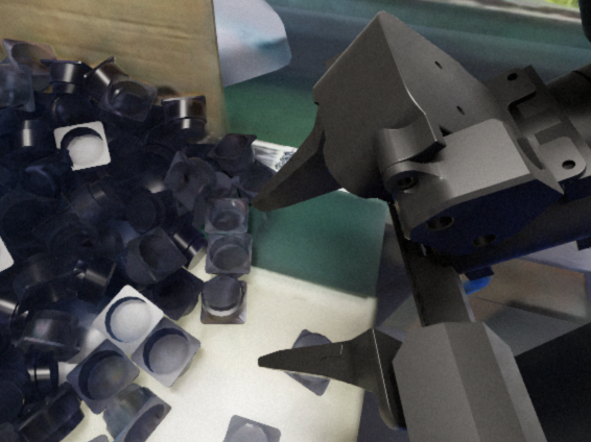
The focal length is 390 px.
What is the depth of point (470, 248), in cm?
10.5
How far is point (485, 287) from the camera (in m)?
0.84
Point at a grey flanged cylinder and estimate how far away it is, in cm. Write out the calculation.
Position in the image: (119, 327)
Opposite edges: (108, 303), (148, 335)
Size in pixels = sqrt((148 - 108)^2 + (335 - 303)^2) = 51 px
Physical size: about 4.4 cm
Depth = focal length * physical size / size in pixels = 390 * 4.4 / 51 = 33.6 cm
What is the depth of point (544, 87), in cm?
13.2
